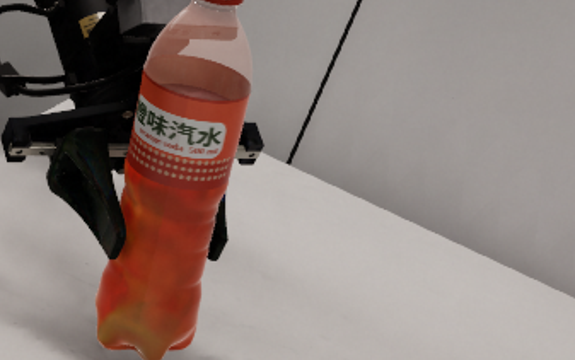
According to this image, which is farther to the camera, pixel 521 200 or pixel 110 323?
pixel 521 200

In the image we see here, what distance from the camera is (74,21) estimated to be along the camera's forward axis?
126.2cm

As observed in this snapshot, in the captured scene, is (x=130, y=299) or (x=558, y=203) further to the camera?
(x=558, y=203)

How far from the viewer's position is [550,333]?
169.4cm

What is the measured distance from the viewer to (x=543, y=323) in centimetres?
171.4

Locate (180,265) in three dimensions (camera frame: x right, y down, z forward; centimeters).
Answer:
(-6.2, 4.9, 117.8)

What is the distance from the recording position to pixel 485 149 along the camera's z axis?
1.848 m

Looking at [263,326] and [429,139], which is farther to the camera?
[429,139]

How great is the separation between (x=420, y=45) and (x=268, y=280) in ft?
1.344

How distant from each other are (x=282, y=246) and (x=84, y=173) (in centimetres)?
44.3

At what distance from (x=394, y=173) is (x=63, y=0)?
649 mm

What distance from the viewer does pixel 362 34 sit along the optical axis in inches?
73.06

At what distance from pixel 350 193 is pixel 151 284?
2.350 ft

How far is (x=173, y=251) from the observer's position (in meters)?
1.173

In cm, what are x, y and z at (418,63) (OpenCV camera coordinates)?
(11.9, -10.5, 184.9)

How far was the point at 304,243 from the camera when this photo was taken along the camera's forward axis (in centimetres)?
164.3

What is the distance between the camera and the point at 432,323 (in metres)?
1.583

